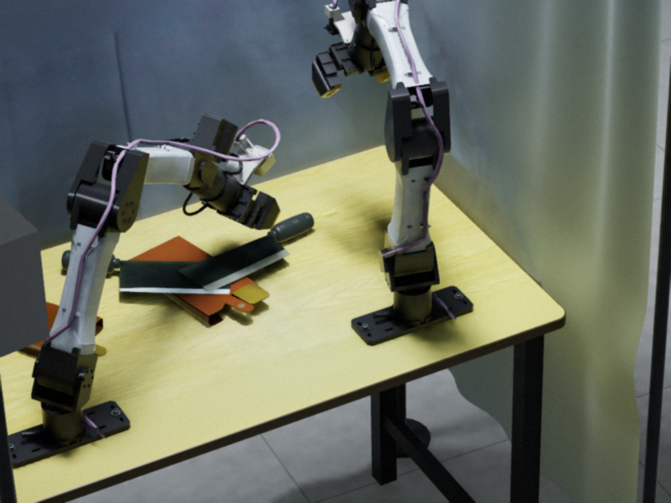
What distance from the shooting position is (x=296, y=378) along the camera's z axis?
159.57 inches

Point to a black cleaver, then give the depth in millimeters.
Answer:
(261,255), 4290 millimeters

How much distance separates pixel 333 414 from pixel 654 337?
1.279 metres

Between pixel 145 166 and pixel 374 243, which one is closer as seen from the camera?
pixel 145 166

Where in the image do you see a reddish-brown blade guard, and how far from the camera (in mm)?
(252, 292), 4205 mm

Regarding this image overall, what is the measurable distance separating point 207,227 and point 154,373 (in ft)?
1.364

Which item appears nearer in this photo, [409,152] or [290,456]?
[409,152]

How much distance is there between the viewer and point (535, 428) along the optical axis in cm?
432.2

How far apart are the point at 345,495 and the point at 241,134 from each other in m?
1.012

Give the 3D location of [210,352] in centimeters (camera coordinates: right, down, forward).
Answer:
(-20.3, 16.3, 411.4)

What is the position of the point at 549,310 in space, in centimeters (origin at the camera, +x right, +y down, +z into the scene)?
(35.3, 9.7, 418.8)

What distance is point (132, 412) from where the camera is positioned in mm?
3990

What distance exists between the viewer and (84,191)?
151.58 inches

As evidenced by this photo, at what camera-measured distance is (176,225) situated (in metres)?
4.412

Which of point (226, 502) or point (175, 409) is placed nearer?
point (175, 409)

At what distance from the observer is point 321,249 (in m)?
4.345

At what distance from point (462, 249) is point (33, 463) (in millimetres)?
875

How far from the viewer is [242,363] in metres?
4.087

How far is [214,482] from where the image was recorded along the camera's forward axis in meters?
4.988
